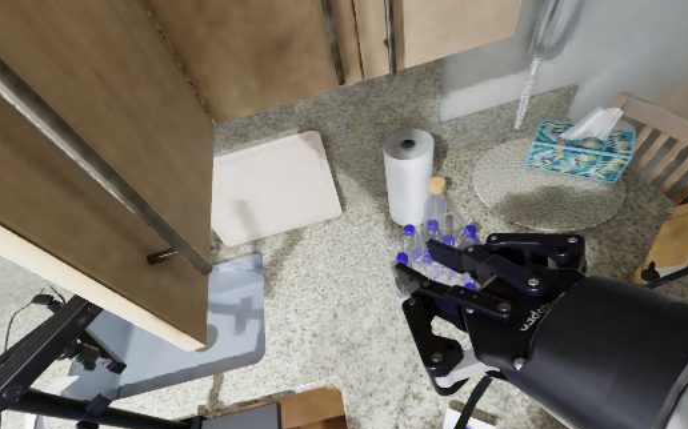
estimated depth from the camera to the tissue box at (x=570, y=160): 89.7 cm.
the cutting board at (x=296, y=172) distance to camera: 101.1 cm.
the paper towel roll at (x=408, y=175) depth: 88.6 cm.
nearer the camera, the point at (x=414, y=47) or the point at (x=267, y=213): The point at (x=414, y=47).
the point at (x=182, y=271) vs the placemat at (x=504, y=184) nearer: The point at (x=182, y=271).
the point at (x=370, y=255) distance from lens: 102.0 cm.
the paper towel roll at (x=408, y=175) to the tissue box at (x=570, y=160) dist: 46.0 cm.
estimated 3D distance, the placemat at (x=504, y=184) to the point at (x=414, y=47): 58.9 cm.
